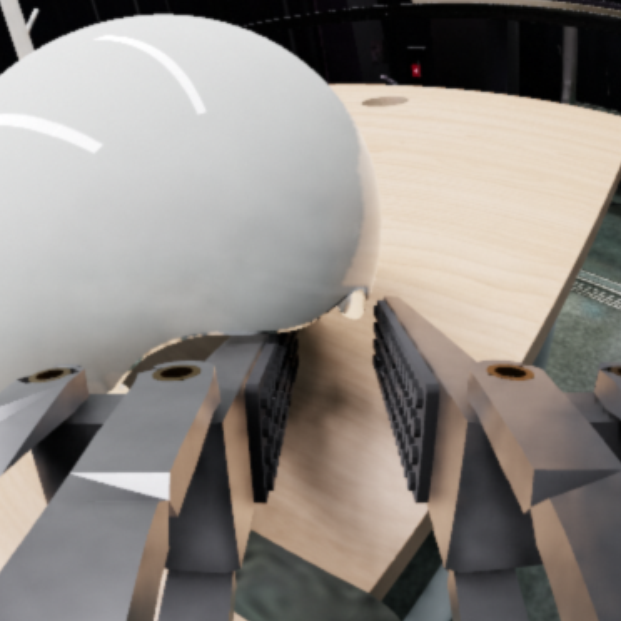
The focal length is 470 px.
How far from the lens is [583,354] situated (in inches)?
38.46

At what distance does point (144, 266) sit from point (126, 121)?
2.5 cm

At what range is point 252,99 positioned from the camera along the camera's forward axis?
0.262 ft

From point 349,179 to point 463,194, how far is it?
182 mm

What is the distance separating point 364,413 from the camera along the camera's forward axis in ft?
0.467

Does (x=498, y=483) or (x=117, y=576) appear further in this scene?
(x=498, y=483)

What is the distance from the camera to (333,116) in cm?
9.6

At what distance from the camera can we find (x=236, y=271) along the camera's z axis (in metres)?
0.079

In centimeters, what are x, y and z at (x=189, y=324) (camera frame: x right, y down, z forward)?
(-2.1, 0.2, 7.9)

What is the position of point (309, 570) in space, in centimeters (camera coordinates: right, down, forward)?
(0.0, 6.4, 10.4)

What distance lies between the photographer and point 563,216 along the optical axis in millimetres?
223

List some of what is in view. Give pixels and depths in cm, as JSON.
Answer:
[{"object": "white egg shaped bowl", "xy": [87, 137], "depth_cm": 6.8}]

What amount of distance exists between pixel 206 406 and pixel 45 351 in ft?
0.148

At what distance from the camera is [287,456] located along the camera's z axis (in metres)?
0.134

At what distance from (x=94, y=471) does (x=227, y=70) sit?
74 mm

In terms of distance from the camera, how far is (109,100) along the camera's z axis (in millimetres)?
70

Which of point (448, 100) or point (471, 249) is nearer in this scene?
point (471, 249)
